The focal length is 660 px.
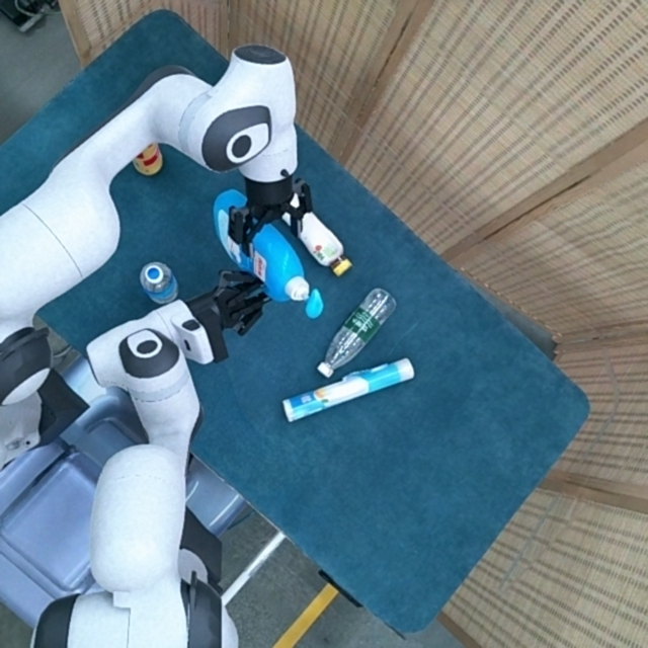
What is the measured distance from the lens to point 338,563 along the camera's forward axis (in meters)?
1.438

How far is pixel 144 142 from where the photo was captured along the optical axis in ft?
2.921

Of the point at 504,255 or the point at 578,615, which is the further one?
the point at 504,255

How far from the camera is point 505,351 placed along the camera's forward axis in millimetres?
1543

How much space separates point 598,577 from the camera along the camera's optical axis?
1403mm

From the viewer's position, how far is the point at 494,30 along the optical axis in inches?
47.98

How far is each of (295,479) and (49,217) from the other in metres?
0.884

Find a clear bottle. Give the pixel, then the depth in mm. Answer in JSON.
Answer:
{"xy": [371, 308], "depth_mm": 1440}

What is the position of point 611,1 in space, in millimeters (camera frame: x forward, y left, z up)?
(1002, -438, 492)

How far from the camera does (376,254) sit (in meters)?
1.520

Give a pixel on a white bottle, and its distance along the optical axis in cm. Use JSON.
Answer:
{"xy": [320, 235], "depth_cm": 144.0}

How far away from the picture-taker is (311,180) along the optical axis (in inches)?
59.61

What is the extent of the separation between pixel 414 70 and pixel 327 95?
43.2 cm

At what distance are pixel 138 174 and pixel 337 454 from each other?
76.2 cm

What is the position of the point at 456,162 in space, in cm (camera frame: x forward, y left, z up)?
(167.7, -33.7, 41.2)

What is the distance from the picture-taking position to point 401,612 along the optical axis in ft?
4.751

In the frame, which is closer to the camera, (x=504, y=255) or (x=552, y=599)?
(x=552, y=599)

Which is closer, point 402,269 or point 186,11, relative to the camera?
point 402,269

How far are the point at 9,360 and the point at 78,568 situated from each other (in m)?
0.745
